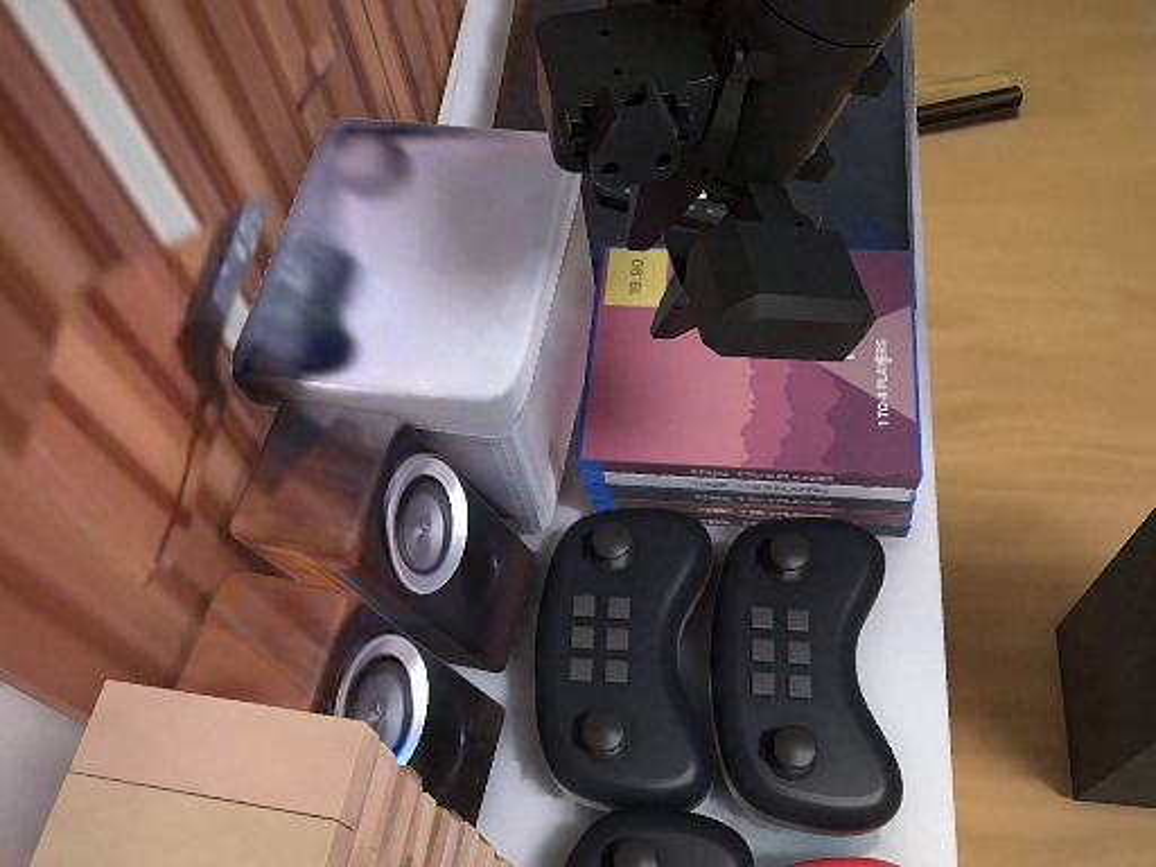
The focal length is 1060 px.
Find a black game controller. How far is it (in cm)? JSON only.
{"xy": [789, 714], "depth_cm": 49.0}
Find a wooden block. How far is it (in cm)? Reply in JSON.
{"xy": [285, 757], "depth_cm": 27.2}
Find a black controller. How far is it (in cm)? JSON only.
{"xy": [628, 597], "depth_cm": 52.7}
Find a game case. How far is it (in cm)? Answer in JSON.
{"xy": [746, 486], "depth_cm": 53.4}
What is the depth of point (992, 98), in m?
1.169
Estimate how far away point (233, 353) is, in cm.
47.9
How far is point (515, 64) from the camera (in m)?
0.693
